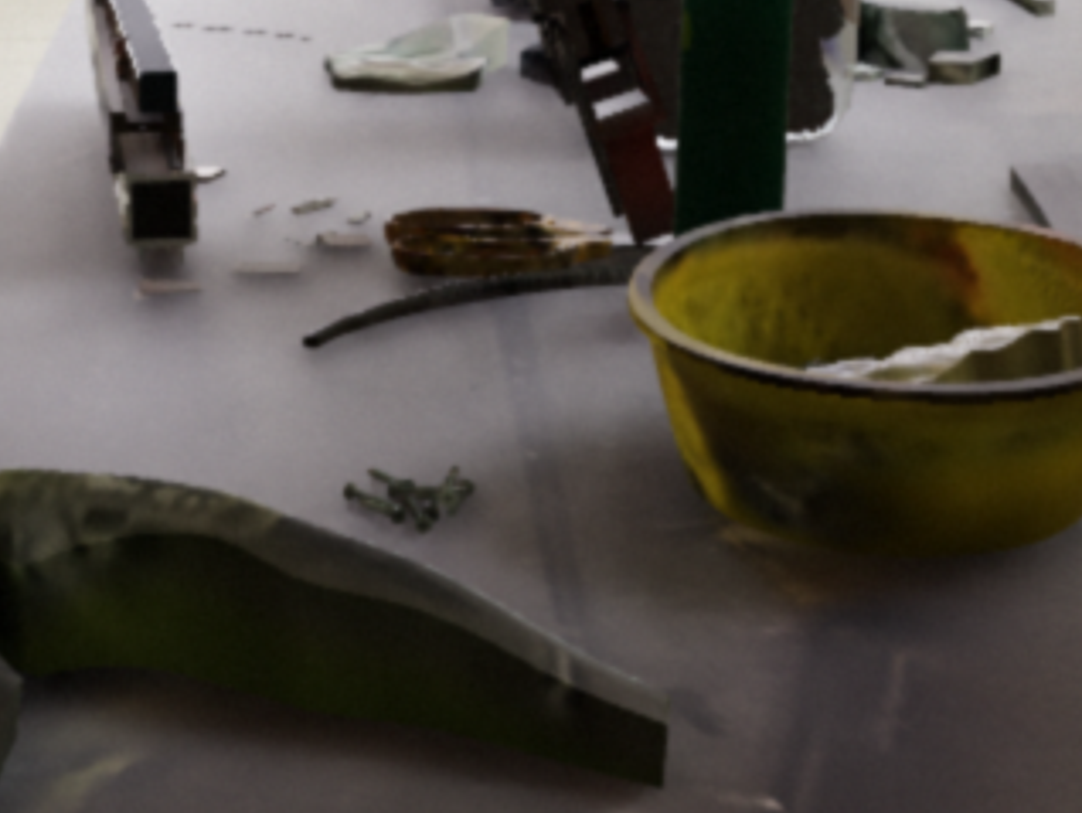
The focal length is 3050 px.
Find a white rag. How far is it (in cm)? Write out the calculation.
Location: (389, 73)
Edge pixels: (323, 62), (506, 49)
Size in pixels = sqrt((506 - 323)**2 + (62 - 49)**2) = 183 px
Physical size ~ 11.0 cm
Depth = focal length * physical size / size in pixels = 3050 * 11.0 / 183 = 183.3 cm
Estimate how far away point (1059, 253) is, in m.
1.12
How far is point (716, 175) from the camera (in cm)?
126.6
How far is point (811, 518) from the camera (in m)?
1.01
